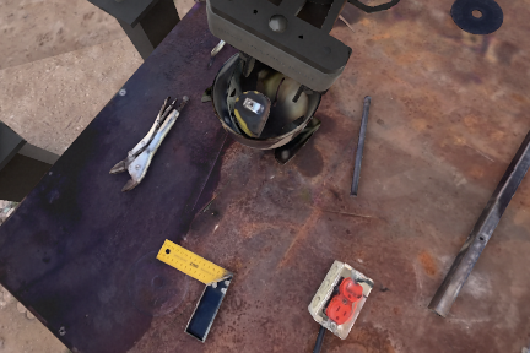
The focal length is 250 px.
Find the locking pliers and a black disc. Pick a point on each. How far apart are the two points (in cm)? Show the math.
Locking pliers: at (152, 144), depth: about 51.1 cm
Black disc: at (464, 6), depth: about 56.7 cm
Gap across the image: about 76.7 cm
Depth gap = 56.7 - 51.1 = 5.6 cm
Total distance = sqrt(gap across the image^2 + depth gap^2) = sqrt(76.7^2 + 5.6^2) = 76.9 cm
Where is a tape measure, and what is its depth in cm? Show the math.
Pixel: (253, 121)
Edge pixels: (242, 130), (258, 92)
Apparent size = sqrt((258 - 242)^2 + (130 - 92)^2) = 41 px
Real size: about 7.8 cm
Distance from the camera = focal length * real size / apparent size = 250 * 7.8 / 41 = 47.6 cm
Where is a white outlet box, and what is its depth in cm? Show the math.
Pixel: (340, 303)
Edge pixels: (324, 327), (356, 270)
Apparent size = sqrt((356 - 324)^2 + (327 - 270)^2) = 65 px
Real size: about 10.3 cm
Distance from the camera = focal length * real size / apparent size = 250 * 10.3 / 65 = 39.6 cm
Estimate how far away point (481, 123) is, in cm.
50.4
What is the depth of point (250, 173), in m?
0.503
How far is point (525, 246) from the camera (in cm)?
44.7
